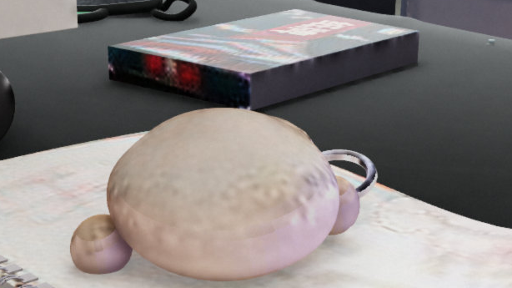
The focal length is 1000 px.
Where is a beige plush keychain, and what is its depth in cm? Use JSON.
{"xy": [239, 164], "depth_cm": 27.4}
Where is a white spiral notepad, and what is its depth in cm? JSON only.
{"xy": [419, 264], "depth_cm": 30.3}
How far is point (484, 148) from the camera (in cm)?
43.9
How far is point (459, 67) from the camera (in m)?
0.579
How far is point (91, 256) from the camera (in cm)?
28.4
